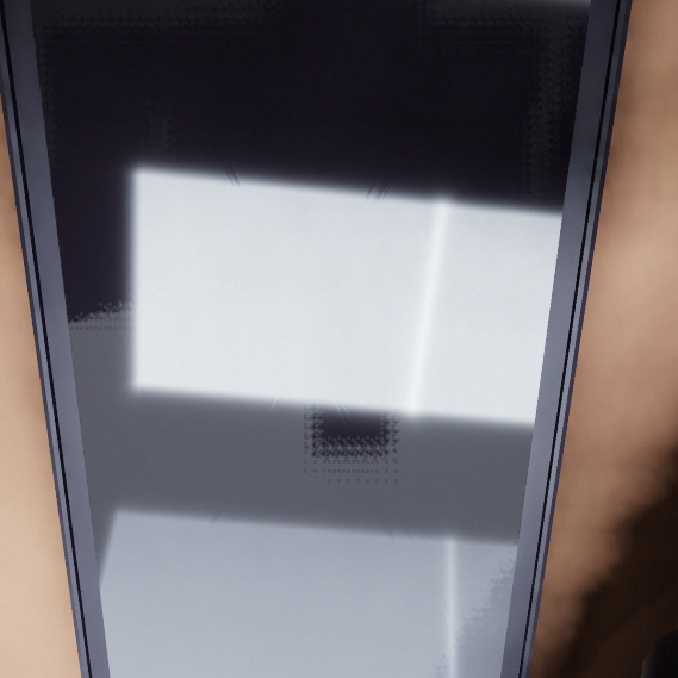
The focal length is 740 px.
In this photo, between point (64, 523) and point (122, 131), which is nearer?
point (122, 131)

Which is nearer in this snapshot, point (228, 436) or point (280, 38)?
point (280, 38)

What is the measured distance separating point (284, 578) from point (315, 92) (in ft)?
0.245

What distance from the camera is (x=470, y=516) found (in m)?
0.114

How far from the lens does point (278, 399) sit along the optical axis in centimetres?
10.6

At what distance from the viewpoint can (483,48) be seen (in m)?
0.086

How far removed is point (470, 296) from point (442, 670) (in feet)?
0.221

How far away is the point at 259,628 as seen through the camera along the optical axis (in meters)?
0.124

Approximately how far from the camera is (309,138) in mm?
91

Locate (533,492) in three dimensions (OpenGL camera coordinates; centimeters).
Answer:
(2.9, -2.3, -11.2)

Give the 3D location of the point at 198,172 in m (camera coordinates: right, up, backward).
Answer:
(-0.018, 0.021, -0.093)

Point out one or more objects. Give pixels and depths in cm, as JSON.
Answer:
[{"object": "black smartphone", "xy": [386, 144], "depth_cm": 9.1}]

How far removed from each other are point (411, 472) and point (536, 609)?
0.033 m

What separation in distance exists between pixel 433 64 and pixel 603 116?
0.022m

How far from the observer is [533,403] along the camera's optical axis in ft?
0.348

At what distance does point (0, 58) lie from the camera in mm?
87

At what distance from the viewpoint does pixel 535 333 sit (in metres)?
0.102
